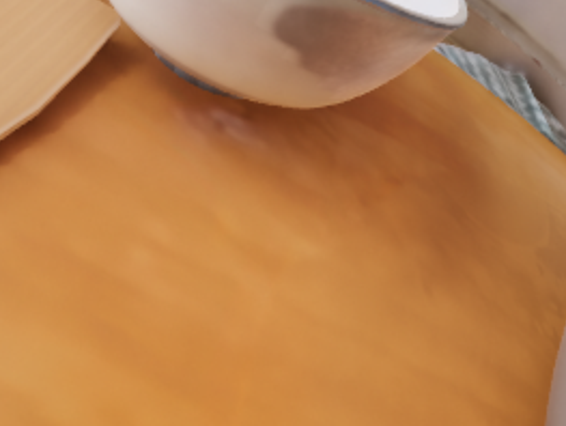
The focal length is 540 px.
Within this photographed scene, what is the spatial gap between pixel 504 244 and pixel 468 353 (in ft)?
0.252

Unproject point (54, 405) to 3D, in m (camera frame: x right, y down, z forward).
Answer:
(-0.045, 0.039, 0.096)

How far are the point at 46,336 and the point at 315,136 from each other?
0.412ft

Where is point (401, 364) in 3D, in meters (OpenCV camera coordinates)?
(0.036, 0.045, 0.155)

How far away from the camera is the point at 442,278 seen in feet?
0.624

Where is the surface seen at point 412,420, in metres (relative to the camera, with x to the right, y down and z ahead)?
(0.038, 0.059, 0.144)

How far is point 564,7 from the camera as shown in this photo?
419 millimetres

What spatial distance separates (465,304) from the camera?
0.190 m

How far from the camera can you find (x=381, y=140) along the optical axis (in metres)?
0.223

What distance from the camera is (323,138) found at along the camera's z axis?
0.200 meters

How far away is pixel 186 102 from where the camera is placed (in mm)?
171

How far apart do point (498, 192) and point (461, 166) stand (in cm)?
2.7

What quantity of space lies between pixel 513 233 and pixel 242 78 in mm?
164

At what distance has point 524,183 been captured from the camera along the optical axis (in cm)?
28.7

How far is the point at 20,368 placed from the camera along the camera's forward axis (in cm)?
9.6

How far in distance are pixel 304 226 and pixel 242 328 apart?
45mm

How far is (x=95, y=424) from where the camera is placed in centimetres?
9.8
